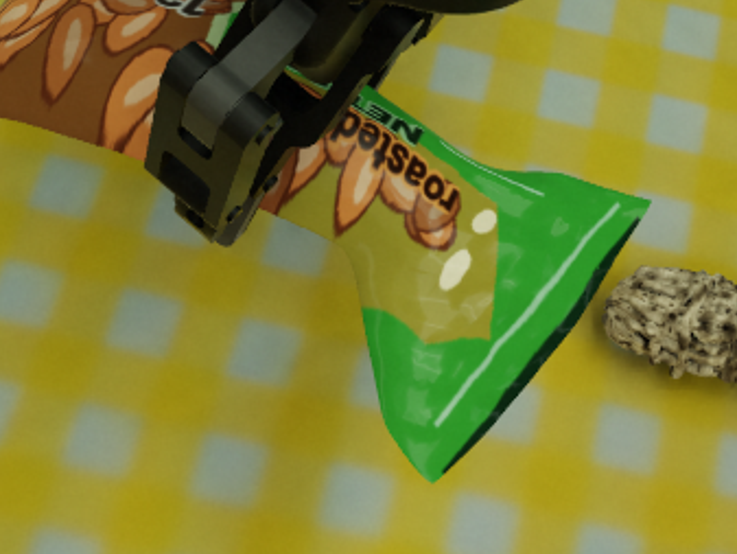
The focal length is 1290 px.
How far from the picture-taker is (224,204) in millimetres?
308

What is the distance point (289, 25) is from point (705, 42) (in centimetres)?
41.1

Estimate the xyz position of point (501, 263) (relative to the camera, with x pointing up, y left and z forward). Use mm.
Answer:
(4, -37, 361)

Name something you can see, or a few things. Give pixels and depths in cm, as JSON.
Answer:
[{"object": "snack bag", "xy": [414, 241], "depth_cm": 35.8}]

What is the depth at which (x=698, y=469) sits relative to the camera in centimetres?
55.5

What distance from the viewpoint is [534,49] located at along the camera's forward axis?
639mm

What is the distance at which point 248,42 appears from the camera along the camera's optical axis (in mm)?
283

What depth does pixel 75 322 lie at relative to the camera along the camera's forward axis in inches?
22.10

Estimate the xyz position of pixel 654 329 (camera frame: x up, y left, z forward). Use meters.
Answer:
(-0.022, -0.120, 0.540)

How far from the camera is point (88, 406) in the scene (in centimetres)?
54.6

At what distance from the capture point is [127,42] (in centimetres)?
36.1

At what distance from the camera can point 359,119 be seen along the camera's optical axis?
0.359 m
